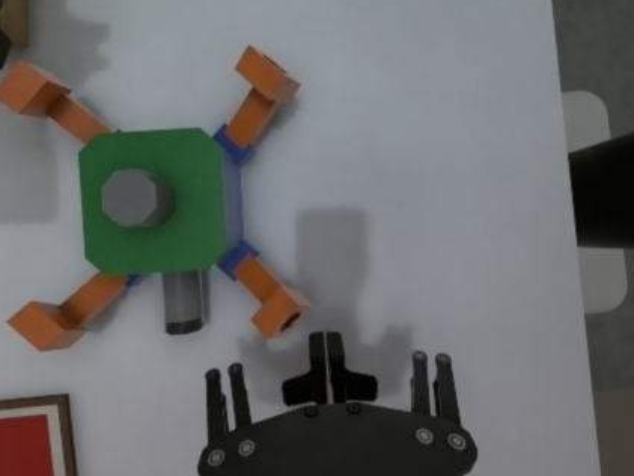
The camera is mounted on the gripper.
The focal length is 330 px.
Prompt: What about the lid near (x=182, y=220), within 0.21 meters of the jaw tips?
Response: yes

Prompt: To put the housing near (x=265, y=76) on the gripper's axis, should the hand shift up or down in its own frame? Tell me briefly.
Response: The gripper should go up.

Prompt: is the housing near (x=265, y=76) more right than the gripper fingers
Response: no

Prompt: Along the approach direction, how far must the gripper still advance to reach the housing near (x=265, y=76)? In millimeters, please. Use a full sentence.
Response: The axial distance from the jaws to the housing near (x=265, y=76) is 29 millimeters.

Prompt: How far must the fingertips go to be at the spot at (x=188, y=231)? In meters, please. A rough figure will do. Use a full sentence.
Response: The gap from the gripper tips to the spot at (x=188, y=231) is around 0.09 meters.

